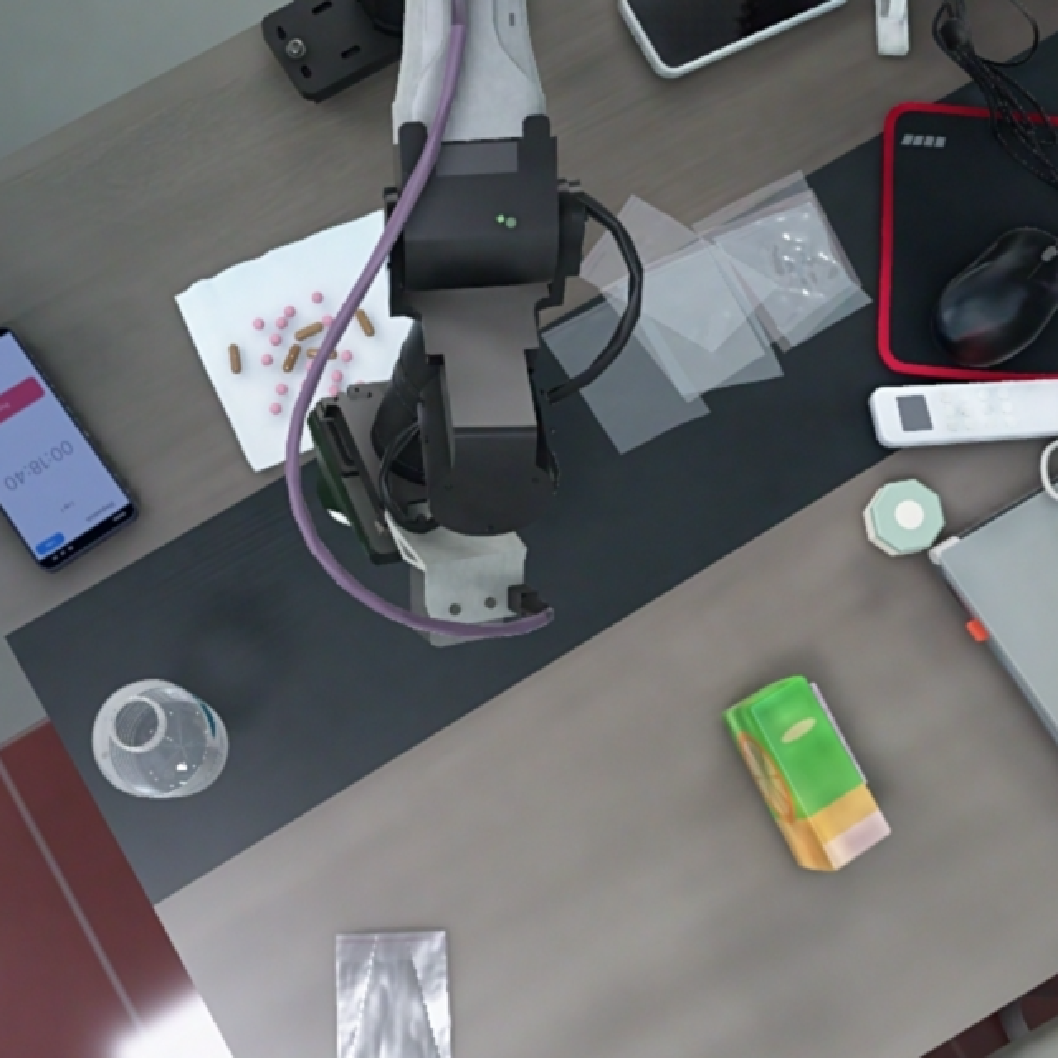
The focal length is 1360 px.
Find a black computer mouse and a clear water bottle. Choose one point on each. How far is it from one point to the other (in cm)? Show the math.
Black computer mouse: pixel (997, 329), depth ≈ 90.4 cm
Clear water bottle: pixel (144, 721), depth ≈ 87.1 cm
Offset across the image ≈ 61.7 cm
Depth offset = 90.4 − 87.1 = 3.3 cm
Distance = √(offset across the image² + depth offset²) = √(61.7² + 3.3²) = 61.8 cm
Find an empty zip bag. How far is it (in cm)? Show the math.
Position in the image: (696, 286)
Opposite edges: (674, 261), (735, 383)
Span in pixels = √((735 − 674)² + (383 − 261)²) = 136 px
Physical span ≈ 9.5 cm
Depth = focal length × physical span ÷ span in pixels = 1360 × 9.5 ÷ 136 = 95.0 cm
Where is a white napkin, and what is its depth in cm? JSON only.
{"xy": [288, 283], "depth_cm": 94.1}
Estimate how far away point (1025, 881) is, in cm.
86.4
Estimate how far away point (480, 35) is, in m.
0.56
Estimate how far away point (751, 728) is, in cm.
82.9
